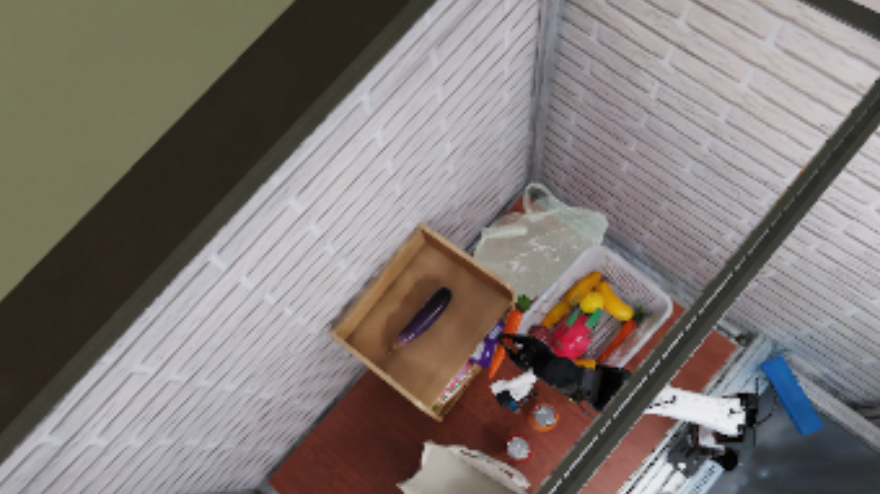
The small wooden shelf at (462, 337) is approximately 0.3 meters in width.
Of the two, the small wooden shelf and the white plastic basket at (650, 314), the one nearest the camera is the small wooden shelf.
